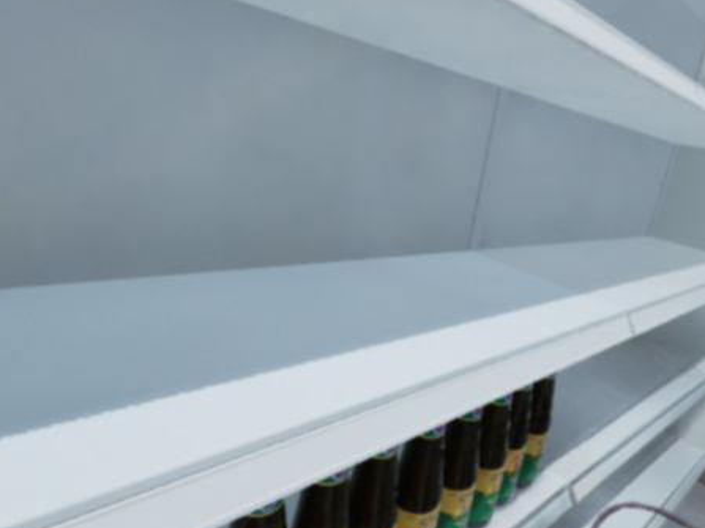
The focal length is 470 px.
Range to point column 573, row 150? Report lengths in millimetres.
963 millimetres.
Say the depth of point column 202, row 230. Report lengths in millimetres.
573 millimetres.
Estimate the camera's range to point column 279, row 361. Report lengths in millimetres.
400 millimetres.
